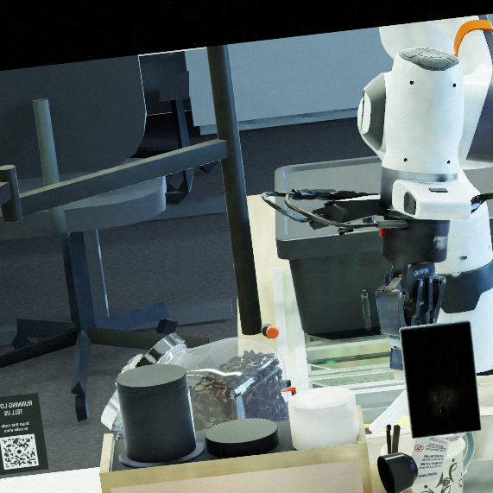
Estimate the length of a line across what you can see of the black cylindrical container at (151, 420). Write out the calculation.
Actual span: about 6.8 cm
Edge pixels: (121, 419), (191, 411)
Span in pixels = sqrt((191 - 121)^2 + (419 - 411)^2) = 70 px
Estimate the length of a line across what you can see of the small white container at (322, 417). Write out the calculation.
Actual span: about 6.4 cm
Edge pixels: (290, 421), (356, 413)
Span in pixels = sqrt((356 - 290)^2 + (421 - 413)^2) = 66 px
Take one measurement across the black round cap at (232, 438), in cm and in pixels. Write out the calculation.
Actual span: about 7.1 cm
Edge pixels: (205, 442), (278, 433)
Span in pixels = sqrt((278 - 205)^2 + (442 - 433)^2) = 74 px
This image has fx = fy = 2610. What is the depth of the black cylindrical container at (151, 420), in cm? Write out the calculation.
Distance = focal length * actual span / span in pixels = 2610 * 6.8 / 70 = 253.5 cm
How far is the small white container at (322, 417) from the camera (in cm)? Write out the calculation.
Distance = focal length * actual span / span in pixels = 2610 * 6.4 / 66 = 253.1 cm
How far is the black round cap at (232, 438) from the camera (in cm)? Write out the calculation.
Distance = focal length * actual span / span in pixels = 2610 * 7.1 / 74 = 250.4 cm
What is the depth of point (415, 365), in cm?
244.9
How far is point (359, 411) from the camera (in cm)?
258.9
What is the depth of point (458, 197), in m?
2.89
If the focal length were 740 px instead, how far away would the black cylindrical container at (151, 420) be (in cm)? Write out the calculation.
Distance = focal length * actual span / span in pixels = 740 * 6.8 / 70 = 71.9 cm
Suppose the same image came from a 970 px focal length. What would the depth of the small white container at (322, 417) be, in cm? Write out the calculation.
Distance = focal length * actual span / span in pixels = 970 * 6.4 / 66 = 94.1 cm
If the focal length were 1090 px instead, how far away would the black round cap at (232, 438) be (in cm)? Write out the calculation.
Distance = focal length * actual span / span in pixels = 1090 * 7.1 / 74 = 104.6 cm
